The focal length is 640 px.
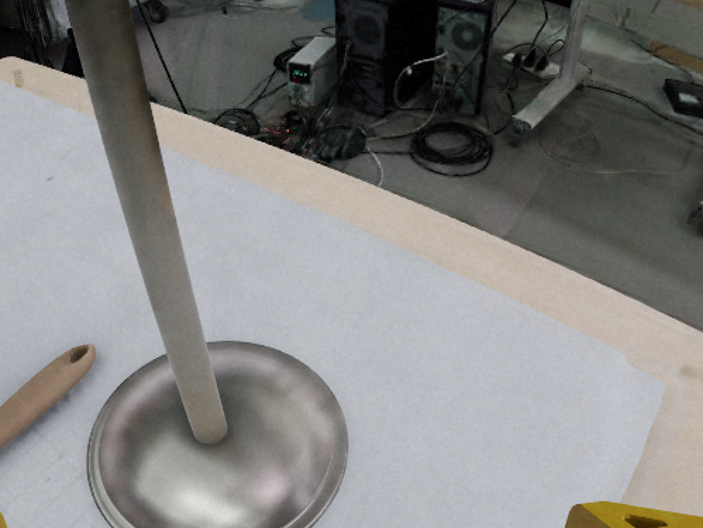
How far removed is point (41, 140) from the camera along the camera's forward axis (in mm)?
583

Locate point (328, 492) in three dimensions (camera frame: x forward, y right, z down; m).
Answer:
(0.324, -0.010, 0.120)

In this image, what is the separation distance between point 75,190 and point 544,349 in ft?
1.31

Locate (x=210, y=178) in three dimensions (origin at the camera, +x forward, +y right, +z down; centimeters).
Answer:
(52.9, -11.8, -7.3)

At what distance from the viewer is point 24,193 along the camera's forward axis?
518mm

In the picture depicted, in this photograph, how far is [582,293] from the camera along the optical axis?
0.47 m

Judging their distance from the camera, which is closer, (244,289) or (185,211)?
(244,289)

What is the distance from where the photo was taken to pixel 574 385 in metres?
0.38

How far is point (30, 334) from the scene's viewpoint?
40.0 centimetres

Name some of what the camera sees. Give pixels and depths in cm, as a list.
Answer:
- brown slotted spoon (13, 416): 33.3 cm
- silver metal utensil stand (192, 431): 33.3 cm

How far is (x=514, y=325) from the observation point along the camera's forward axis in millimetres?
413

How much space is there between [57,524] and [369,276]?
0.26 m

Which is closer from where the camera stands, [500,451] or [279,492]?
[279,492]

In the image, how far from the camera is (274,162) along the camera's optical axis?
582mm

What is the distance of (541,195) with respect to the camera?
1.58m

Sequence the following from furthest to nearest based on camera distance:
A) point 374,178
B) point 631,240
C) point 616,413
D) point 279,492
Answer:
point 374,178 > point 631,240 > point 616,413 > point 279,492

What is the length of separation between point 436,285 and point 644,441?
17.4cm

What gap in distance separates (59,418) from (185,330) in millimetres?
152
